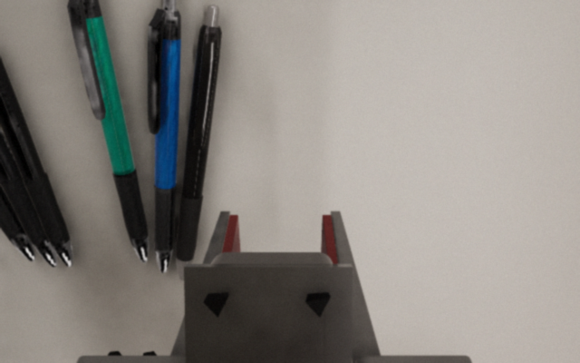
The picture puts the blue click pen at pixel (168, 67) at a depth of 195 mm.
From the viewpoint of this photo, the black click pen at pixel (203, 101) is 197 mm away.
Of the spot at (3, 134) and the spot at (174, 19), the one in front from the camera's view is the spot at (174, 19).
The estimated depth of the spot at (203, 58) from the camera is 189 mm.
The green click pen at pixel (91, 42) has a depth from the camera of 190 mm.
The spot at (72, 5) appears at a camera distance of 180 mm.
